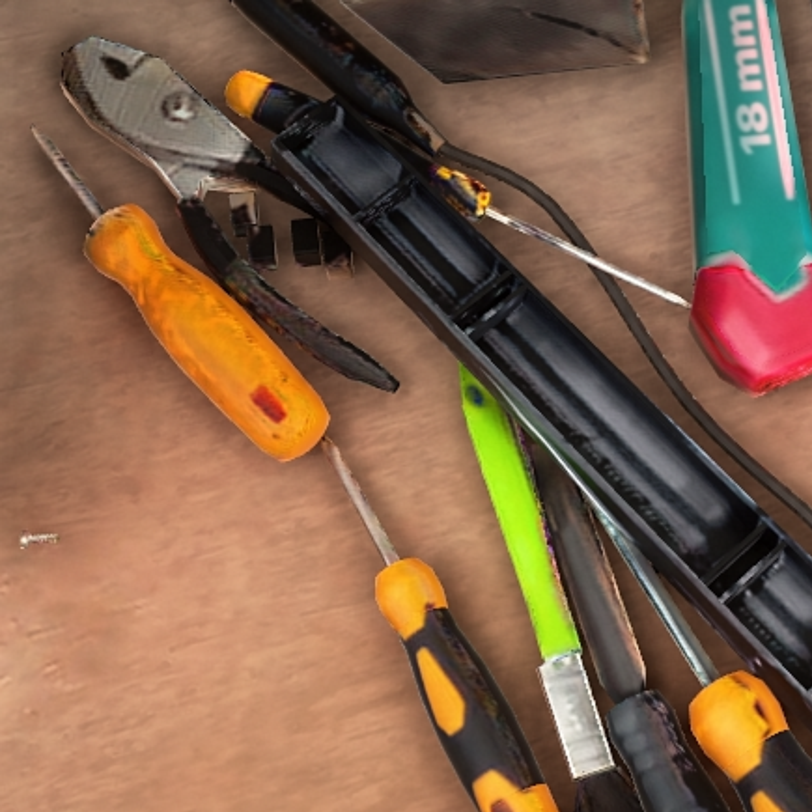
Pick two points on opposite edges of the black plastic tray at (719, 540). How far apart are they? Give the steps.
Actual size ~ 3.2 cm
Edge pixels: (563, 472), (643, 392)
Size in the image = sqrt((643 - 563)**2 + (472 - 392)**2) = 113 px
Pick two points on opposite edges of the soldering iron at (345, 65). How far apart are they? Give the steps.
Actual size ~ 1.7 cm
Edge pixels: (326, 88), (363, 45)
Size in the image = sqrt((363 - 326)**2 + (88 - 45)**2) = 57 px
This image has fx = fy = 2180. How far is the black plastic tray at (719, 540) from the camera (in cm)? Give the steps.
Distance = focal length * actual size / size in the image = 2180 * 3.2 / 113 = 61.7 cm
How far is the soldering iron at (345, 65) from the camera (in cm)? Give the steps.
Distance = focal length * actual size / size in the image = 2180 * 1.7 / 57 = 65.0 cm
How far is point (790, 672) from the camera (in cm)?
60.4
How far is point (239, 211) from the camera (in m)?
0.650
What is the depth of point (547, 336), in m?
0.633
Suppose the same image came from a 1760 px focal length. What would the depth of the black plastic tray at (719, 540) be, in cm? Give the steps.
Distance = focal length * actual size / size in the image = 1760 * 3.2 / 113 = 49.8 cm
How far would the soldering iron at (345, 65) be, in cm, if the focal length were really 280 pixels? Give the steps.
Distance = focal length * actual size / size in the image = 280 * 1.7 / 57 = 8.4 cm
